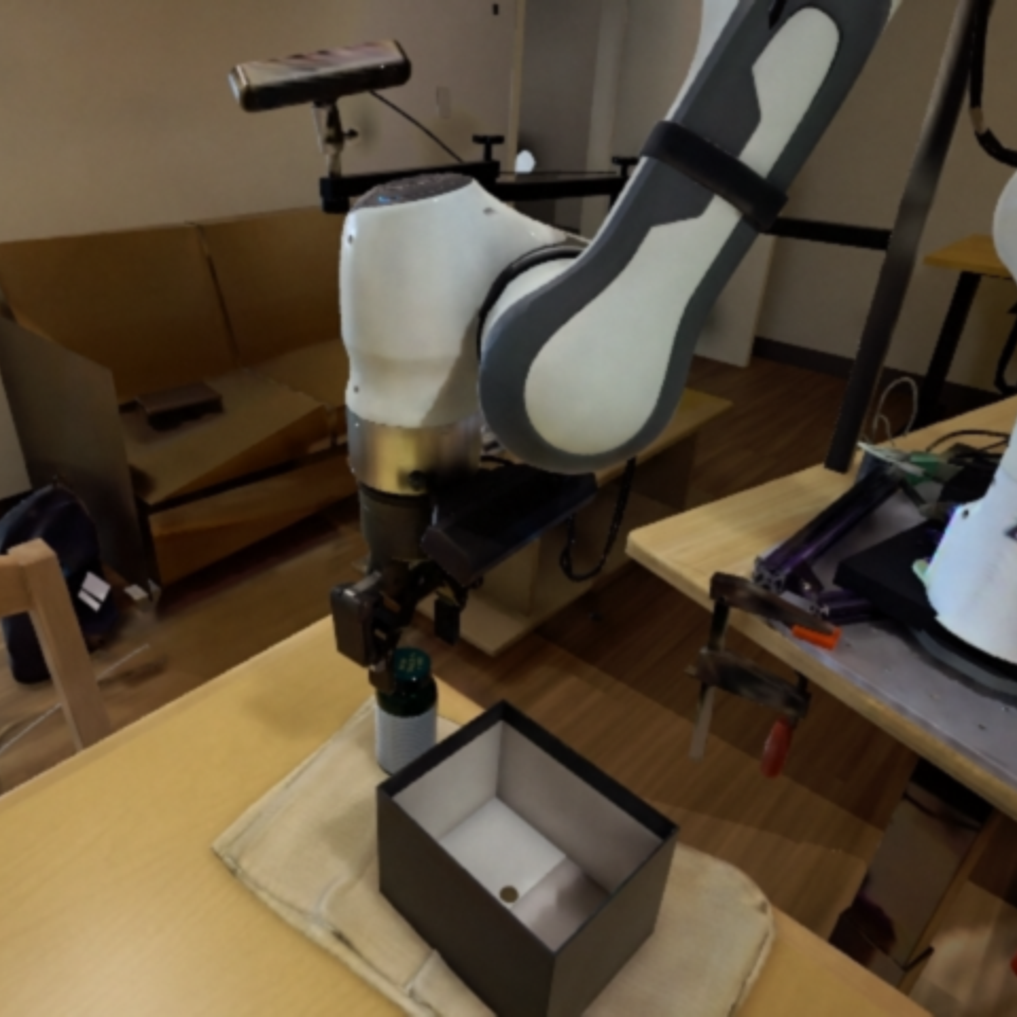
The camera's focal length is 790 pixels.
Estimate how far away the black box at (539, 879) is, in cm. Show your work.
Real size ≈ 18.6 cm
Edges: (406, 765), (631, 958)
Size in the image = √((631 - 406)² + (958 - 765)²) = 296 px
Distance = focal length · real size / size in the image = 790 · 18.6 / 296 = 49.6 cm
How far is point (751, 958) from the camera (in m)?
0.518
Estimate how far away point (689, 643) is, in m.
2.029
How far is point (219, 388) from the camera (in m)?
2.418
